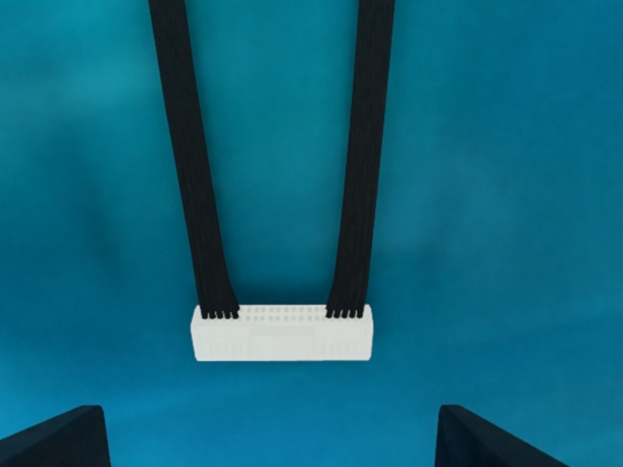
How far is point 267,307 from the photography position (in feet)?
0.311

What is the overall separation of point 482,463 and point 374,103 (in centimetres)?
4.4

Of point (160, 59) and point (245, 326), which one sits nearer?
point (160, 59)

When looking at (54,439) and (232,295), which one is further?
(232,295)

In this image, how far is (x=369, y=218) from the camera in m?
0.083

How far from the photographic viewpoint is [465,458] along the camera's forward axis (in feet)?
0.217

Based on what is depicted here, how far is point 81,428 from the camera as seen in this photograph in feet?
0.236

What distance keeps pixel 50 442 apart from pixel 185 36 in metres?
0.049

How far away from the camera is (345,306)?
3.59 inches

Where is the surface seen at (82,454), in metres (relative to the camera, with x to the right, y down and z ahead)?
(-0.029, 0.028, 0.072)

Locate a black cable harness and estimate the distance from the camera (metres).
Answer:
(208, 234), 0.084 metres

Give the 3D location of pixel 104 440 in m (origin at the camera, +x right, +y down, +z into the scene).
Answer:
(-0.029, 0.029, 0.080)

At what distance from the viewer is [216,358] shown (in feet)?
0.312

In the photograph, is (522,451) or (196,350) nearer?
(522,451)

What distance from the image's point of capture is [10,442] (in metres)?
0.061

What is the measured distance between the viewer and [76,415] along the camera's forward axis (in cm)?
7.3

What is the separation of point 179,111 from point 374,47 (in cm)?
2.6

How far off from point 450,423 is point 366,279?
0.98 inches
